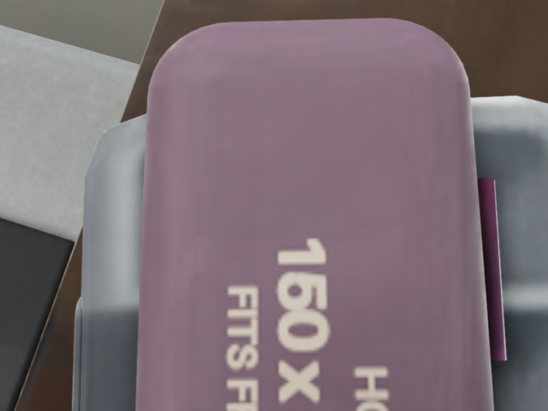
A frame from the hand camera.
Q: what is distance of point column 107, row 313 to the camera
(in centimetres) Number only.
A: 12.8
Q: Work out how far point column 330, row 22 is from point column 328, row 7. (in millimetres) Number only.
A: 125
